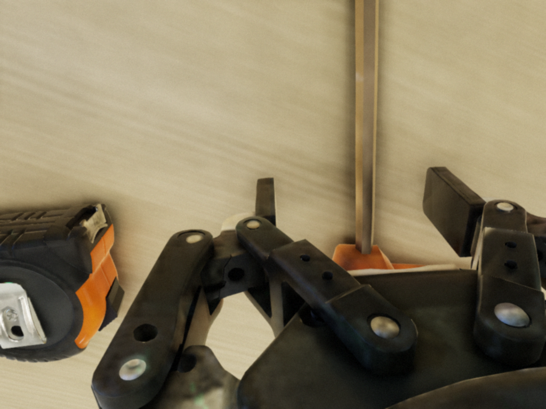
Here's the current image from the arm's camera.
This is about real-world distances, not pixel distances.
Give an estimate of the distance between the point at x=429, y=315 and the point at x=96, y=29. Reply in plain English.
Straight-line distance, the point at x=429, y=315 to the point at x=96, y=29: 154mm.
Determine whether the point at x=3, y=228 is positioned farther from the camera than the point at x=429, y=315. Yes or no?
yes
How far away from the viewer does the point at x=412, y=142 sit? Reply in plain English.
The point at x=412, y=142 lies at roughly 175mm from the camera.
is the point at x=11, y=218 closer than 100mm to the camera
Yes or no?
no
